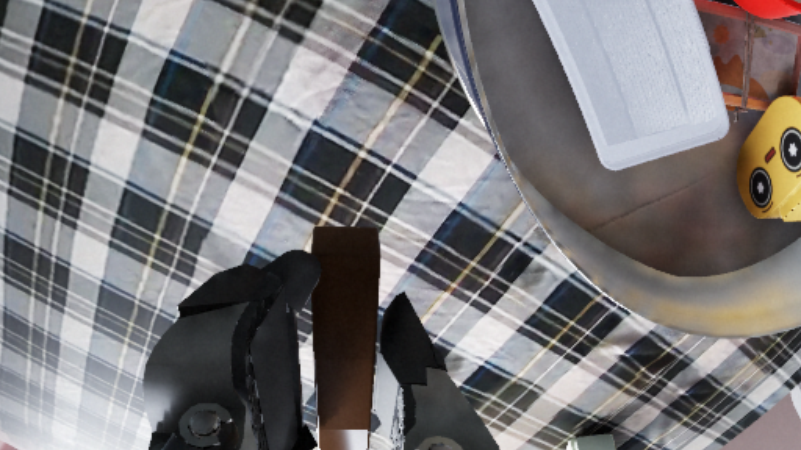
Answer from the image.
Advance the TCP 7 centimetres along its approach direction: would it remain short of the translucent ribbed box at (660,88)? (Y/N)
N

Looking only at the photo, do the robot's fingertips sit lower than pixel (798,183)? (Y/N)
Y

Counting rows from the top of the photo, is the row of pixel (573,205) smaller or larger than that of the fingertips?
smaller

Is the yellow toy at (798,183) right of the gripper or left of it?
right

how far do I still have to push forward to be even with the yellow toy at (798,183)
3.3 centimetres

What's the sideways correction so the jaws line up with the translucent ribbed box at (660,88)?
right 10.2 centimetres

